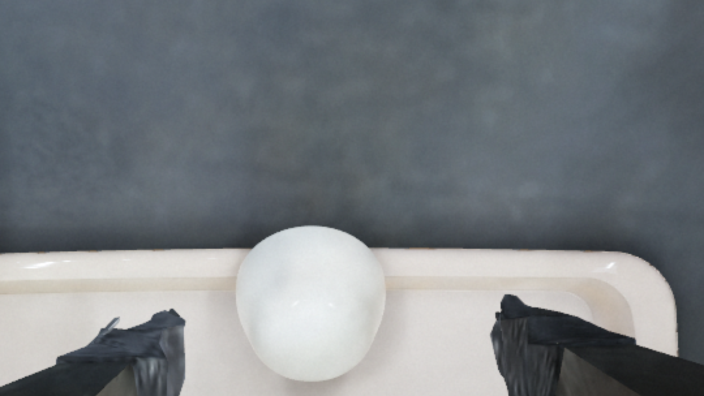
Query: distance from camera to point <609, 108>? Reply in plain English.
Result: Point <609, 108> sits about 20.1 centimetres away.
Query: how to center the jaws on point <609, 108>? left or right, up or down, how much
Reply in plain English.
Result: Shift it 7.6 centimetres to the right and 1.8 centimetres up.
